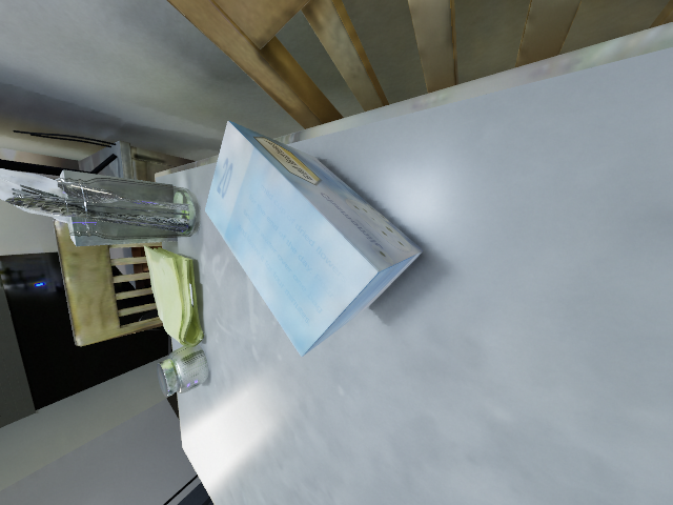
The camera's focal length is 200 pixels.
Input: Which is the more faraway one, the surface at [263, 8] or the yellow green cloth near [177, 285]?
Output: the yellow green cloth near [177, 285]
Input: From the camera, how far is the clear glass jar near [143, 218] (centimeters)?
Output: roughly 27.5 cm
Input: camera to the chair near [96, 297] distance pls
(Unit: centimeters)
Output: roughly 67.2 cm
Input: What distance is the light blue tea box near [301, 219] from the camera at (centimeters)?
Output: roughly 9.3 cm
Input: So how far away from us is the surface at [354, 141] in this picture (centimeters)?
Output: roughly 16.0 cm
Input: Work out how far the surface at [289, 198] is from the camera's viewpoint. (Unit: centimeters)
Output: roughly 9.6 cm
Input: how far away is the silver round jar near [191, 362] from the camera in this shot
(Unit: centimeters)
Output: roughly 36.8 cm
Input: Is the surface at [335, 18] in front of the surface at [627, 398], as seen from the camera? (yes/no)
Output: no
